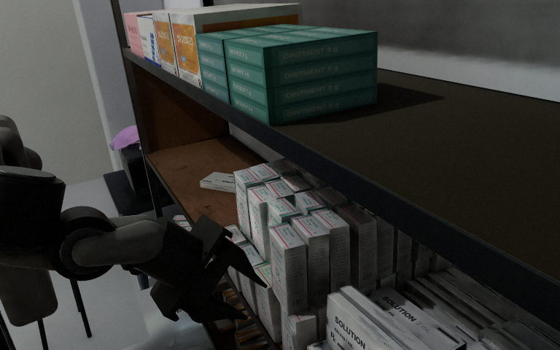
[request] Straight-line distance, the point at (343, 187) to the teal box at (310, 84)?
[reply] 188 mm
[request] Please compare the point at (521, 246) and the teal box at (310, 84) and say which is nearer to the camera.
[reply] the point at (521, 246)
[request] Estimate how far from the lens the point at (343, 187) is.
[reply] 385 mm
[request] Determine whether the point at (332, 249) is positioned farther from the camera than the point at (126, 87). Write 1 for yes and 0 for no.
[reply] 0
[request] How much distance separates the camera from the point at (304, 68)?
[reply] 516 mm
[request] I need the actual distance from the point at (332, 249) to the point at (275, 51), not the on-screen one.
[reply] 275 mm
